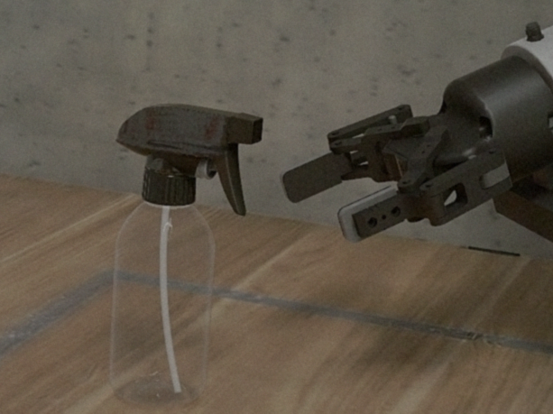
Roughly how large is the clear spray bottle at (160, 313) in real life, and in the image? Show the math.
Real size ≈ 12.0 cm
Opposite edges: (155, 406), (167, 205)
Size in pixels = √((167 − 155)² + (406 − 205)²) = 201 px
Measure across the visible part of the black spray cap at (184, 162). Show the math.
Real size ≈ 6.0 cm
Opposite edges: (179, 205), (193, 105)
Size in pixels = √((193 − 179)² + (205 − 105)²) = 101 px
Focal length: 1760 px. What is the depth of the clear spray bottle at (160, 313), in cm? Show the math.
Distance from the camera = focal length × real size ÷ size in pixels = 1760 × 12.0 ÷ 201 = 105.1 cm
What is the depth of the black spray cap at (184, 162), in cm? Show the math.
Distance from the camera = focal length × real size ÷ size in pixels = 1760 × 6.0 ÷ 101 = 104.6 cm
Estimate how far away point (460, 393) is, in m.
1.113
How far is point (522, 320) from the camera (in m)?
1.269
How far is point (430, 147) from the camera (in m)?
1.073
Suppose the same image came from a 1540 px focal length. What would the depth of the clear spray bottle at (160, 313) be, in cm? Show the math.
Distance from the camera = focal length × real size ÷ size in pixels = 1540 × 12.0 ÷ 201 = 91.9 cm
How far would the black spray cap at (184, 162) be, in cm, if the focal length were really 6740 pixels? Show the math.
Distance from the camera = focal length × real size ÷ size in pixels = 6740 × 6.0 ÷ 101 = 400.4 cm
